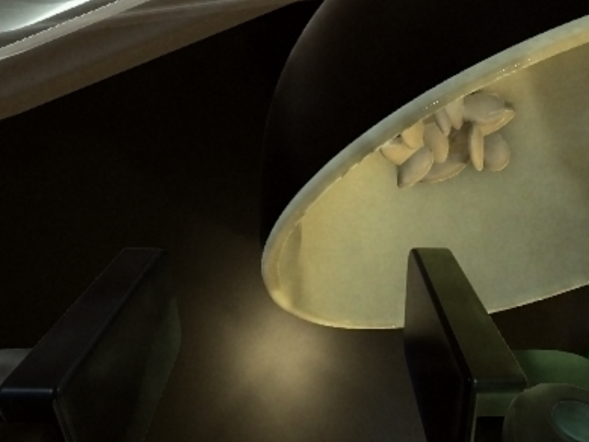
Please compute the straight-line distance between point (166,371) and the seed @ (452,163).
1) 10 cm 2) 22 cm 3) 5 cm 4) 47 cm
1) 10 cm
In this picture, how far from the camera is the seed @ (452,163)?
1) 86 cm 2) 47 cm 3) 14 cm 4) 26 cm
3) 14 cm
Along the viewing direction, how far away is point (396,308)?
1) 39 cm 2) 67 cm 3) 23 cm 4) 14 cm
4) 14 cm
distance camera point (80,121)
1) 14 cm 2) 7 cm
1) 14 cm
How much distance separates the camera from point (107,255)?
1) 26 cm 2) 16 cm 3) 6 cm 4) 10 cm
2) 16 cm
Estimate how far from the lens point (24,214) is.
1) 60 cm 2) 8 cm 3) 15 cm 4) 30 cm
3) 15 cm
